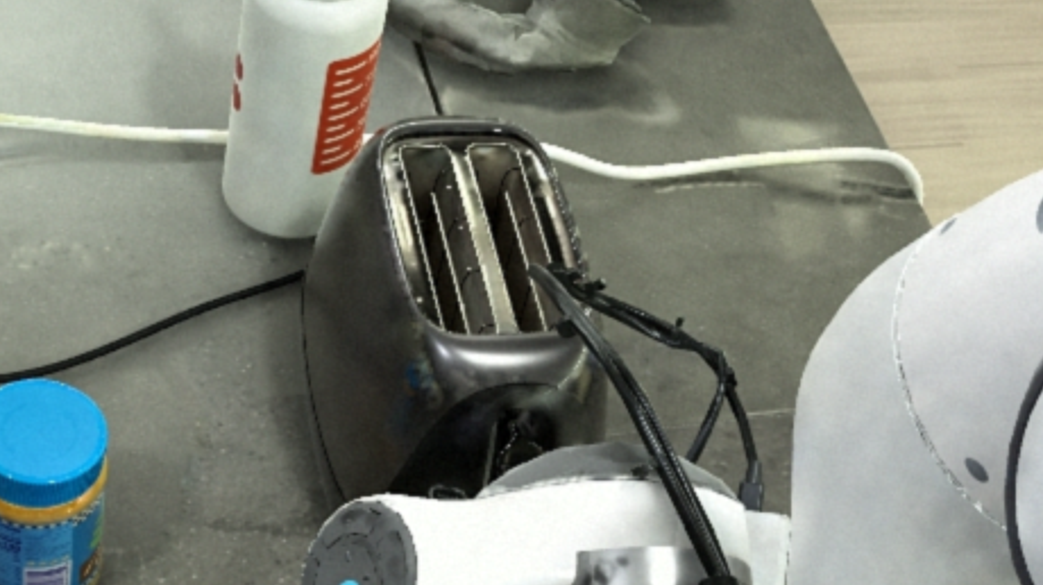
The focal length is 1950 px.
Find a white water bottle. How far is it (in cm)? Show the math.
Position in the image: (286, 159)
Opposite edges: (234, 81), (369, 100)
Size in pixels = √((369 − 234)² + (100 − 81)²) = 136 px
Physical size ≈ 8.9 cm
Distance from the camera = focal length × physical size / size in pixels = 1950 × 8.9 / 136 = 127.6 cm
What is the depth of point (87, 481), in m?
1.037
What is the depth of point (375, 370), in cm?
110.0
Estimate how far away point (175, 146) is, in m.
1.386
